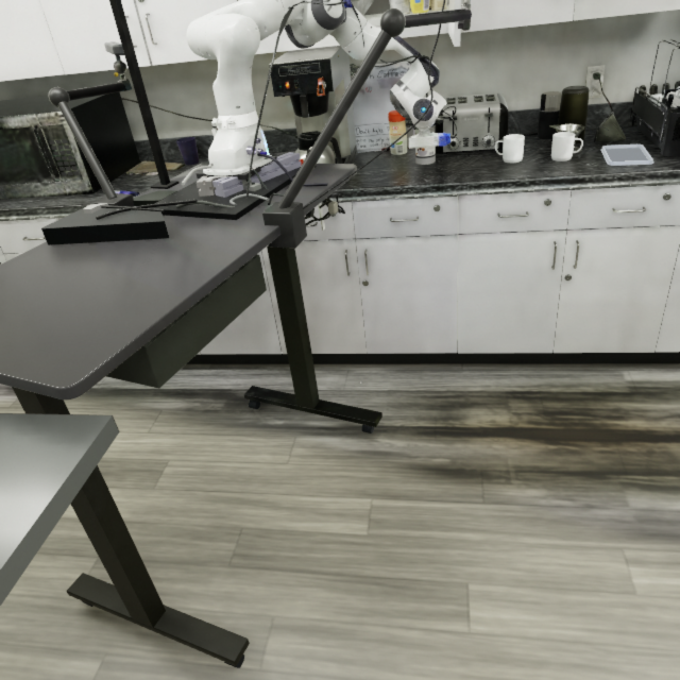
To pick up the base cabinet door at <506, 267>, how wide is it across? 0.40 m
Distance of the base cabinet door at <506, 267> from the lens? 2.23 m
